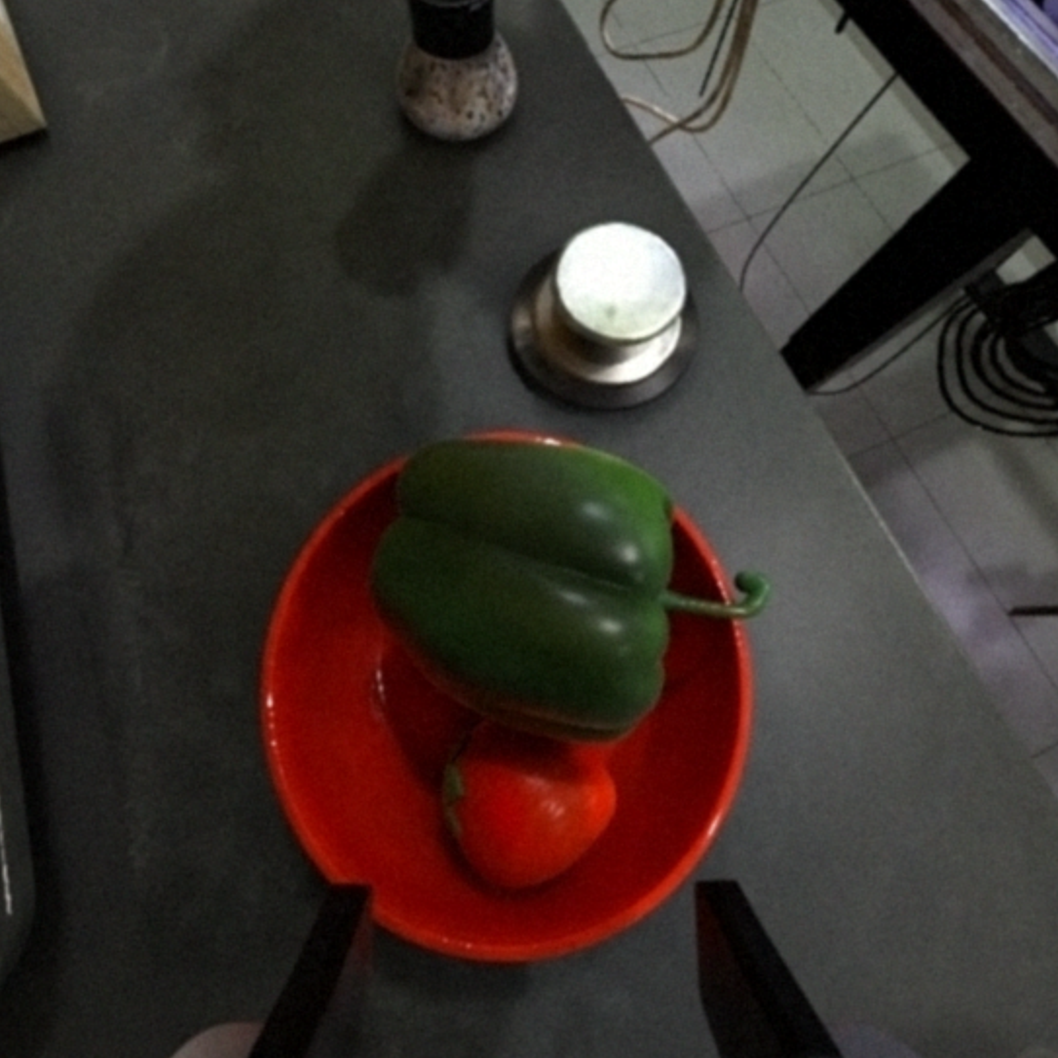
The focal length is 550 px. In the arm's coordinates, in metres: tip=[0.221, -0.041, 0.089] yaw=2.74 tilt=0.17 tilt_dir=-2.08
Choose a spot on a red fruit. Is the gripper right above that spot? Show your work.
Red fruit: pixel (507, 793)
Where the gripper would land: (524, 844)
Offset right in the picture ≈ -0.005 m
Offset up in the picture ≈ 0.011 m
Picture right, in the arm's axes = (cos(yaw), sin(yaw)) = (cos(2.74), sin(2.74)) = (-0.920, 0.391)
Picture up, in the arm's axes = (-sin(yaw), cos(yaw)) = (-0.391, -0.920)
Move = offset right * picture right + offset up * picture up = -0.005 * (-0.920, 0.391) + 0.011 * (-0.391, -0.920) = (0.000, -0.012) m
New position = tip + move = (0.221, -0.041) + (0.000, -0.012) = (0.221, -0.053) m
Length of the move = sqrt(0.000^2 + (-0.012)^2) = 0.012 m
Lined up (within 0.02 m)? 0.012 < 0.02, so yes
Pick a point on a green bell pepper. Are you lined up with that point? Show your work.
Green bell pepper: pixel (505, 608)
Where the gripper would land: (524, 844)
Offset right in the picture ≈ -0.005 m
Offset up in the picture ≈ 0.059 m
Picture right, in the arm's axes = (cos(yaw), sin(yaw)) = (cos(2.74), sin(2.74)) = (-0.920, 0.391)
Picture up, in the arm's axes = (-sin(yaw), cos(yaw)) = (-0.391, -0.920)
Move = offset right * picture right + offset up * picture up = -0.005 * (-0.920, 0.391) + 0.059 * (-0.391, -0.920) = (-0.018, -0.056) m
New position = tip + move = (0.221, -0.041) + (-0.018, -0.056) = (0.203, -0.097) m
Length of the move = sqrt((-0.018)^2 + (-0.056)^2) = 0.059 m
Lined up (within 0.02 m)? 0.059 >= 0.02, so no
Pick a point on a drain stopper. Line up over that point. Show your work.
Drain stopper: pixel (630, 326)
Where the gripper would land: (524, 844)
Offset right in the picture ≈ 0.041 m
Offset up in the picture ≈ 0.159 m
Picture right, in the arm's axes = (cos(yaw), sin(yaw)) = (cos(2.74), sin(2.74)) = (-0.920, 0.391)
Picture up, in the arm's axes = (-sin(yaw), cos(yaw)) = (-0.391, -0.920)
Move = offset right * picture right + offset up * picture up = 0.041 * (-0.920, 0.391) + 0.159 * (-0.391, -0.920) = (-0.100, -0.130) m
New position = tip + move = (0.221, -0.041) + (-0.100, -0.130) = (0.121, -0.171) m
Length of the move = sqrt((-0.100)^2 + (-0.130)^2) = 0.164 m
Already lined up (within 0.02 m)? 0.164 >= 0.02, so no
